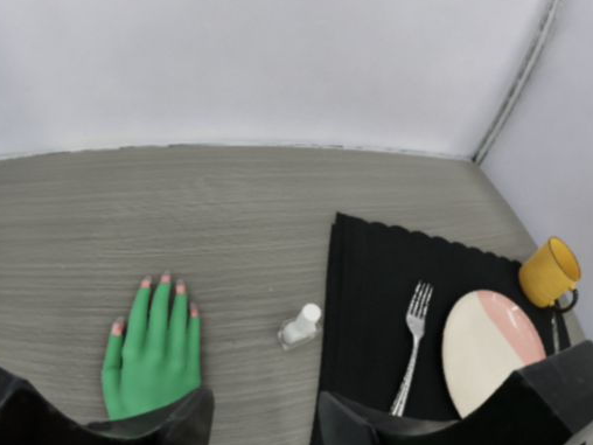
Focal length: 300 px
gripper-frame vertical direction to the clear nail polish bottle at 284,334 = down
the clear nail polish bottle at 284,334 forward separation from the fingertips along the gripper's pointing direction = 12.7 cm
